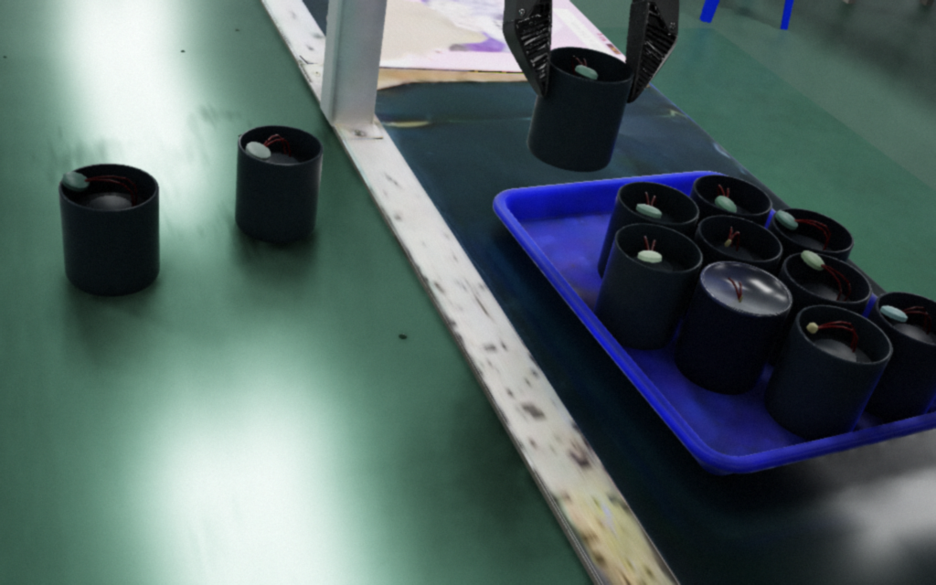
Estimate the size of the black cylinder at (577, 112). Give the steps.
True size: about 9.2 cm
Edge pixels: (562, 168), (595, 50)
Size in the image = sqrt((595 - 562)^2 + (168 - 50)^2) = 123 px
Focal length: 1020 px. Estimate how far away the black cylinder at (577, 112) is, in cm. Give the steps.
Distance from the camera = focal length * true size / size in the image = 1020 * 9.2 / 123 = 76.3 cm
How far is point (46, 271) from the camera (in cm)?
70.4
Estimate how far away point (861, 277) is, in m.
0.729
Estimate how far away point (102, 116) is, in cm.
89.5
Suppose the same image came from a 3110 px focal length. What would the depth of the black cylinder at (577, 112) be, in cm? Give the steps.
Distance from the camera = focal length * true size / size in the image = 3110 * 9.2 / 123 = 232.6 cm
